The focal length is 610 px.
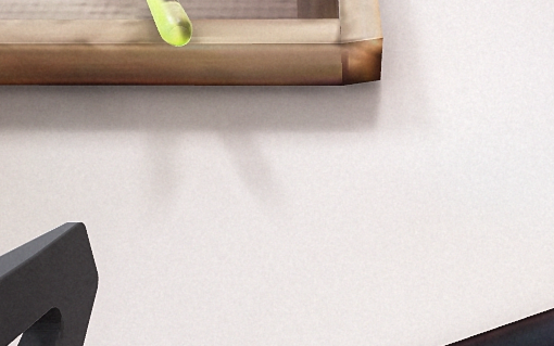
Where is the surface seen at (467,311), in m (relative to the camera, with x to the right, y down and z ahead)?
(0.053, 0.039, 0.169)

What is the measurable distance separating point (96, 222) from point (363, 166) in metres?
0.09

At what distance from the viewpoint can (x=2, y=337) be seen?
8.5 centimetres

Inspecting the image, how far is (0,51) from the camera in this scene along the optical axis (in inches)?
8.70

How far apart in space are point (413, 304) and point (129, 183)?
0.322ft

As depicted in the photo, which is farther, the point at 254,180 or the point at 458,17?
the point at 458,17

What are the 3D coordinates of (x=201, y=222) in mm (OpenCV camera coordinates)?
(-23, 15, 194)

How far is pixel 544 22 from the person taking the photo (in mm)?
231

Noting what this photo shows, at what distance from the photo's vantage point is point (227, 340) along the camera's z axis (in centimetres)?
17.2

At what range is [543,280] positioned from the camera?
0.564ft

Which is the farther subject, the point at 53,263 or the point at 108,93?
the point at 108,93

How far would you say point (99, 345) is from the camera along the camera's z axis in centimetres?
17.5

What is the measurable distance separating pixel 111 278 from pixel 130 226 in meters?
0.02

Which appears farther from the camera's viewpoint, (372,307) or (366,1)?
(366,1)

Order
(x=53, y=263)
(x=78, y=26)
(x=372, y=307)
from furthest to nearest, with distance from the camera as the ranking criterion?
(x=78, y=26) → (x=372, y=307) → (x=53, y=263)

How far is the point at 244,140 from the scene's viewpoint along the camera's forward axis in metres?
0.21

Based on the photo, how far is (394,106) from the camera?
21.3cm

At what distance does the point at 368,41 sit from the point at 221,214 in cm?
7.5

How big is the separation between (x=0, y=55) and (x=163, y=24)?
2.67 inches

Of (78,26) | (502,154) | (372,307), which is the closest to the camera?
(372,307)

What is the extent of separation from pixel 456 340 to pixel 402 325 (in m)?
0.01

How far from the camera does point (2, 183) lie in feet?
0.69

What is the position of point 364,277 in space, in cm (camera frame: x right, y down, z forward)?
(2.5, 3.0, 17.8)
